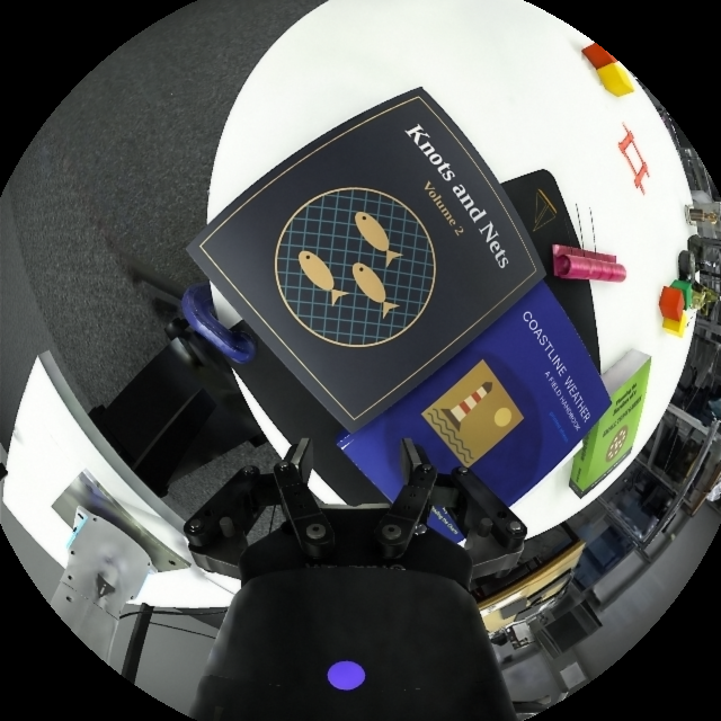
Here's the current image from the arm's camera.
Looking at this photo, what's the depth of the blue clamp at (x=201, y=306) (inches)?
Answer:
8.9 inches
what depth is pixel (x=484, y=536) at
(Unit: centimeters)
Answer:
8.6 centimeters
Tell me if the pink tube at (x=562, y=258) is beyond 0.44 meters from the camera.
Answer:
no
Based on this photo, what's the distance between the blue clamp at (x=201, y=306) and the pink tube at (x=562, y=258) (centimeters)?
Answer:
39.2 centimeters
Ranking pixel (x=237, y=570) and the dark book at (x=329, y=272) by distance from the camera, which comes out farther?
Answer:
the dark book at (x=329, y=272)
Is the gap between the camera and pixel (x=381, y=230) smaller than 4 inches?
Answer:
no
